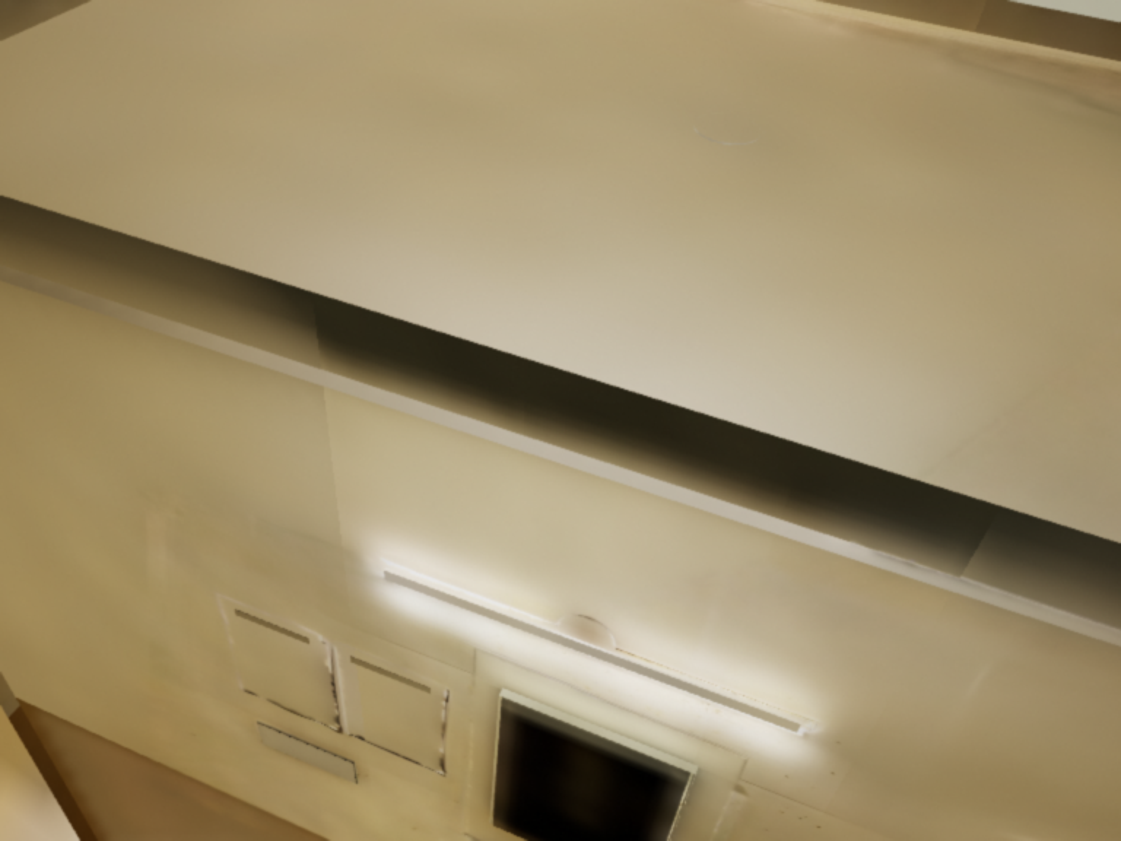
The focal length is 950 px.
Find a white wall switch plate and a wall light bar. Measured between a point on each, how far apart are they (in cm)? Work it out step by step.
White wall switch plate: at (302, 754), depth ≈ 186.9 cm
Wall light bar: at (651, 675), depth ≈ 127.3 cm
Difference in the image plane ≈ 70.3 cm
Depth difference = 186.9 - 127.3 = 59.6 cm
Total distance = sqrt(difference in the image plane^2 + depth difference^2) = sqrt(70.3^2 + 59.6^2) = 92.2 cm
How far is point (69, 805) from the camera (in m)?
2.660
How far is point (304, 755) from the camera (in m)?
1.871
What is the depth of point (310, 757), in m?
1.865
